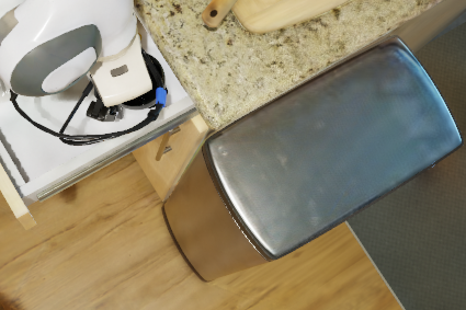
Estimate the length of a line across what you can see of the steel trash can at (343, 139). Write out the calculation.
Actual size ≈ 73.9 cm
Endpoints: (172, 238), (437, 86)
Size in pixels = √((437 − 172)² + (238 − 86)²) = 305 px
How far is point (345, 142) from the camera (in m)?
1.07
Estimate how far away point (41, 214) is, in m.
1.60
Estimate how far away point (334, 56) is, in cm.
88.7
